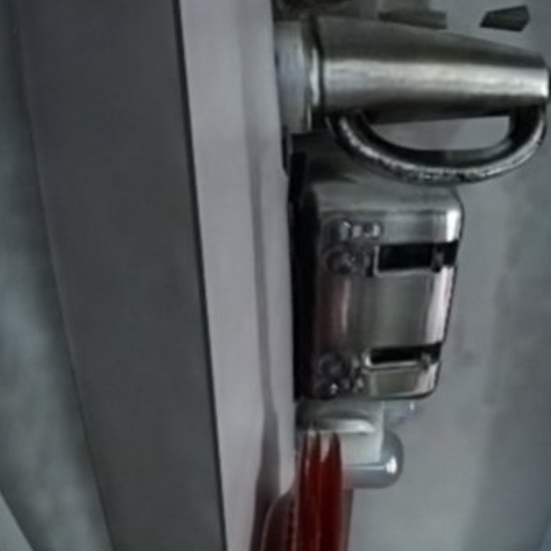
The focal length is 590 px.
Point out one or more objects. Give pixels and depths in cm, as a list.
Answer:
- steel kettle (449, 69): 49.3 cm

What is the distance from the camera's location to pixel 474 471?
0.96m

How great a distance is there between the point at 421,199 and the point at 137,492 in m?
0.46

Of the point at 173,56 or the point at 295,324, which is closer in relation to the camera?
the point at 173,56

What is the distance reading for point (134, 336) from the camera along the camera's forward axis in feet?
0.46

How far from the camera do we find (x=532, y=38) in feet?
2.32

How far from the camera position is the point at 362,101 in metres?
0.50

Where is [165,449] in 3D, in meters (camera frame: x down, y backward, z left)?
(0.047, -0.153, 0.029)

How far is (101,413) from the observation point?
0.494 ft

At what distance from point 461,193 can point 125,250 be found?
73.0cm

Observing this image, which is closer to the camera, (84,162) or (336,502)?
(84,162)

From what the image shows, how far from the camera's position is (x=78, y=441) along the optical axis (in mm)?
181

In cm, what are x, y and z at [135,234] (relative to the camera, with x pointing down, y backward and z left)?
(-0.9, -13.2, 3.2)

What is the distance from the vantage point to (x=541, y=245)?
81.2 centimetres

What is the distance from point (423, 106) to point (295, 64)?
137 mm

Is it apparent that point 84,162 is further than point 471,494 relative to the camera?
No

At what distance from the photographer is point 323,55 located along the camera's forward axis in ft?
1.59

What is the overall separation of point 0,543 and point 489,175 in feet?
1.49
